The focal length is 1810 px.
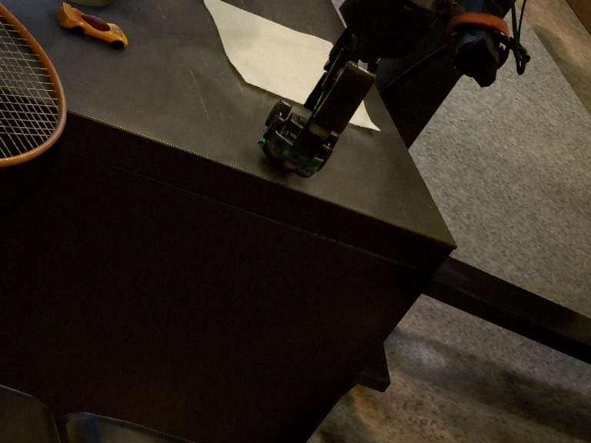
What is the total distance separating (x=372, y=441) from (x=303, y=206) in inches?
22.95

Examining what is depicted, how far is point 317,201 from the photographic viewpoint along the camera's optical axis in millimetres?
1648

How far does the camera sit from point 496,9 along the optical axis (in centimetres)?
158.9

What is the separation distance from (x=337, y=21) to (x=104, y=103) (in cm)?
52.3

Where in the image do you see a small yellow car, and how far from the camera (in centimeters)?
(76, 24), 161.2 centimeters

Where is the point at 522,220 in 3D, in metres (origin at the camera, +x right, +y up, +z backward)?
(0.369, 0.002, -2.942)

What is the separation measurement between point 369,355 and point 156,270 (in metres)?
0.26

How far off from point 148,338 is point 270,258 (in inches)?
5.48

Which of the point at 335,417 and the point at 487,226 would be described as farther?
the point at 487,226

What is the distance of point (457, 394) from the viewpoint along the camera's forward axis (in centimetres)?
236.5

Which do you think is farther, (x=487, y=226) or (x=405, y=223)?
(x=487, y=226)

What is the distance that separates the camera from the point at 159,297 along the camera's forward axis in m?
1.67

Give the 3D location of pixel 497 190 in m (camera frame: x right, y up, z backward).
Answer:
(0.334, 0.051, -2.982)

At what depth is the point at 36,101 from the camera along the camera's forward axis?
1.48m

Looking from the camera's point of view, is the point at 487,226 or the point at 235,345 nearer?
the point at 235,345

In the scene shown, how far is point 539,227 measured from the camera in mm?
2962

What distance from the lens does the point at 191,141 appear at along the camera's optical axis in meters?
1.59

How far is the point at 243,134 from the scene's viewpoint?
1657 millimetres
